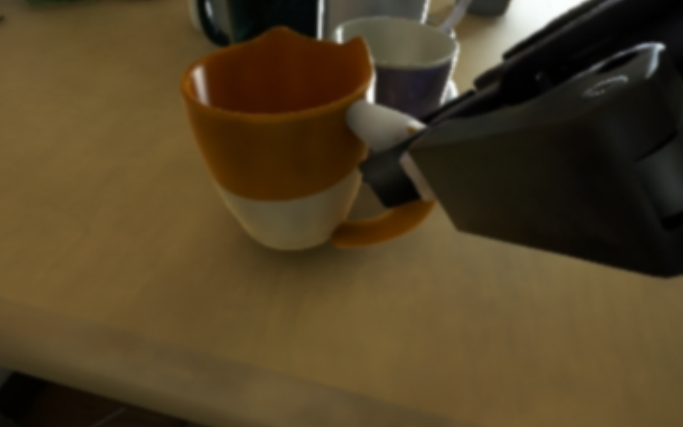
* **the spot at (665,294) distance to camera (inches):** 9.0
* **the spot at (243,20) depth (inches):** 13.7
* **distance camera to the spot at (394,380) (inches):** 7.2
* **lens-to-spot at (71,223) distance (inches):** 9.4
* **Euclidean distance the spot at (394,380) to the spot at (665,294) (inches):** 6.7
